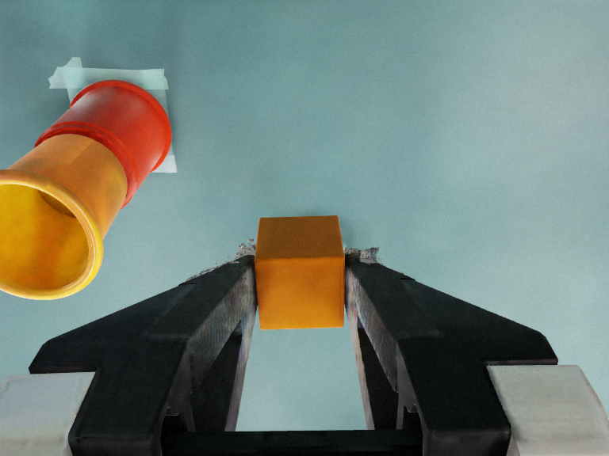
### what is distance of the orange cube at (295, 270) to the camera
Give it in mm.
146 mm

### The yellow orange cup at (67, 240) — depth? Give it in mm.
260 mm

### Estimate how far from the lens point (540, 359) is. Give it in mm.
84 mm

### whats closer to the camera point (410, 208) or point (403, 323)
point (403, 323)

### Point (437, 20) — depth? Give it in mm.
302 mm

### Distance from the orange cube at (295, 270) to the yellow orange cup at (67, 240)? Give it in mm.
160 mm

### Distance from point (410, 208) to point (403, 323)? Give it in mm.
271 mm

### Where along the depth axis is point (26, 272), counting from the camera? Give it in mm.
234 mm

